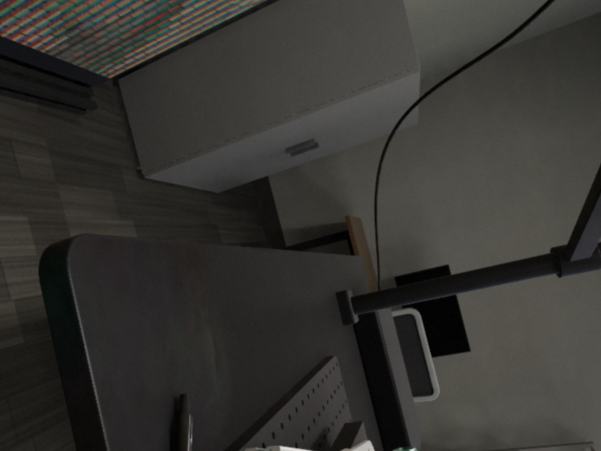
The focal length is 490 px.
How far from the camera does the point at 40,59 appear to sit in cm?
150.1

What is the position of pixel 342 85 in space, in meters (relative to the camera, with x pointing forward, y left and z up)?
(1.960, -0.125, 0.500)

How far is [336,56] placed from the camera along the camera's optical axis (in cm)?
196.7

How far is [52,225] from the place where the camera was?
1.487 metres

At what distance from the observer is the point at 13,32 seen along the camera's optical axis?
1304 millimetres

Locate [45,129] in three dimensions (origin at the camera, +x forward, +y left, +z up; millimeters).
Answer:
(1605, 887, 332)

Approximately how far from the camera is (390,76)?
1.928 m

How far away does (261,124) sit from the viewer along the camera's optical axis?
6.620 feet

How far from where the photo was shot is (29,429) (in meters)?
1.142

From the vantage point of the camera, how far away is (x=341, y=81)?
1.961 metres

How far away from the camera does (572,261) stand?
811mm
